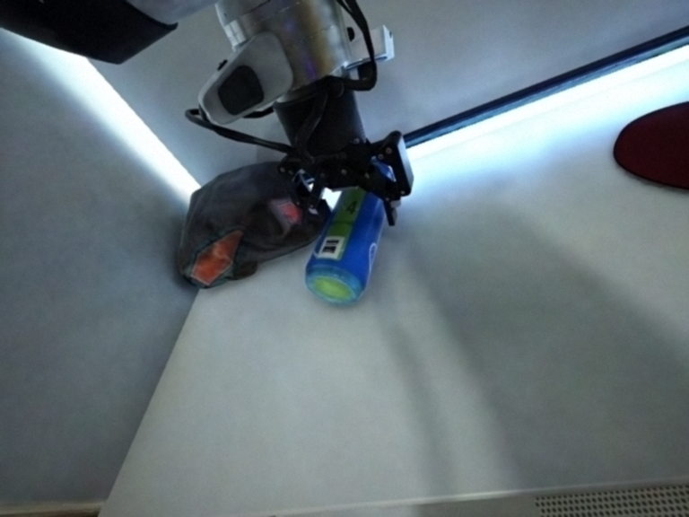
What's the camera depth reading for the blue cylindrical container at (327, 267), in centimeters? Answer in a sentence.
It's roughly 24.1 centimeters from the lens.
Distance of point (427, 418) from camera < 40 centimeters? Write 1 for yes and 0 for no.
1
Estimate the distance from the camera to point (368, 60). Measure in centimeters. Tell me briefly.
Close to 24.2 centimeters.
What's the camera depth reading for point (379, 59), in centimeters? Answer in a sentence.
Point (379, 59) sits about 24.6 centimeters away.
